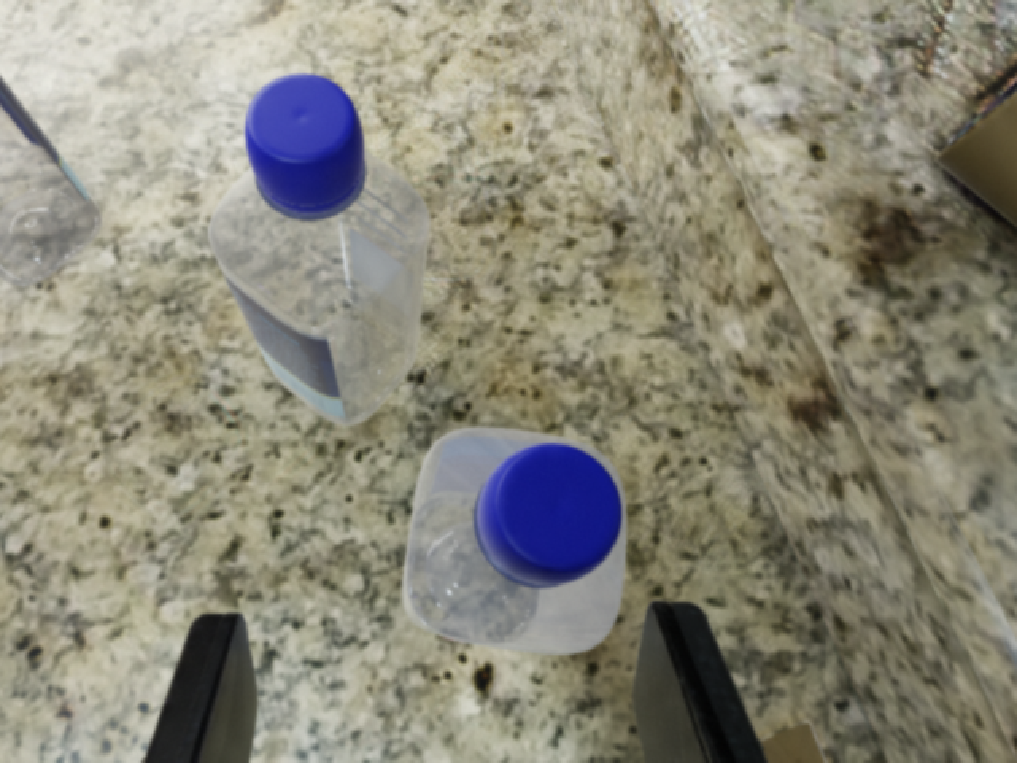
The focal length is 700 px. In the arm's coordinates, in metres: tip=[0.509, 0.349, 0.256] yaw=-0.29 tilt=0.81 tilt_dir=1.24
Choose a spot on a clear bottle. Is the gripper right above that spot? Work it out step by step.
Clear bottle: pixel (336, 356)
Where the gripper would land: (408, 619)
Error right in the image ≈ -0.028 m
Error up in the image ≈ 0.087 m
Image right, in the arm's axes = (cos(yaw), sin(yaw)) = (cos(-0.29), sin(-0.29)) = (0.958, -0.286)
Image up, in the arm's axes = (-sin(yaw), cos(yaw)) = (0.286, 0.958)
Move = error right × image right + error up × image up = -0.028 × (0.958, -0.286) + 0.087 × (0.286, 0.958) = (-0.002, 0.091) m
New position = tip + move = (0.509, 0.349) + (-0.002, 0.091) = (0.507, 0.440) m
Distance to move = √((-0.002)² + 0.091²) = 0.091 m
Lined up (within 0.02 m)? 0.091 ≥ 0.02, so no
